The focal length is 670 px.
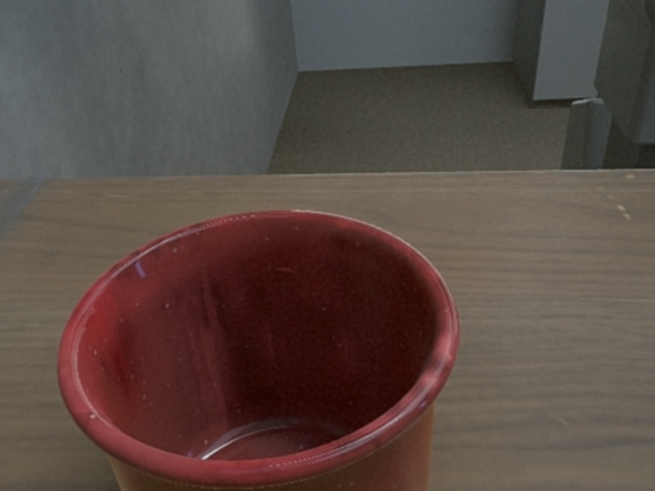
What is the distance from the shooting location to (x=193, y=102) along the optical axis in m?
1.454

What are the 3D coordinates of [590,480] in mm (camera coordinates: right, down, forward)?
(79, 71, 205)

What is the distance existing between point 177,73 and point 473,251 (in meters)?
1.160

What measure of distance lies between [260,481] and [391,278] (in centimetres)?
7.2

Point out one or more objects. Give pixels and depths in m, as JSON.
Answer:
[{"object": "red cup", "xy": [187, 369], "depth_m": 0.198}]

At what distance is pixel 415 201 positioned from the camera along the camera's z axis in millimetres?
345

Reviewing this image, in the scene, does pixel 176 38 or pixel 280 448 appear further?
pixel 176 38

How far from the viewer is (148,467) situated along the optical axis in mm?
119

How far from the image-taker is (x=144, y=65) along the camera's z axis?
117.2 centimetres

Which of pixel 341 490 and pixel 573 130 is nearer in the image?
pixel 341 490

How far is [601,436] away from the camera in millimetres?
219

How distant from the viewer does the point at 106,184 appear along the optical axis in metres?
0.379

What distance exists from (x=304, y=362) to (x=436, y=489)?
0.182 feet

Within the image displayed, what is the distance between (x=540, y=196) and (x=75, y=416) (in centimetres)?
26.9

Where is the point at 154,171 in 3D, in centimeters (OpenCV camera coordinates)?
(-31.4, -13.4, 120.5)

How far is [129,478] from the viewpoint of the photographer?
137mm

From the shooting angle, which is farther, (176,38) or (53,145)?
(176,38)

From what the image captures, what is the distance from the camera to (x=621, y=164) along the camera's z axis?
756 millimetres
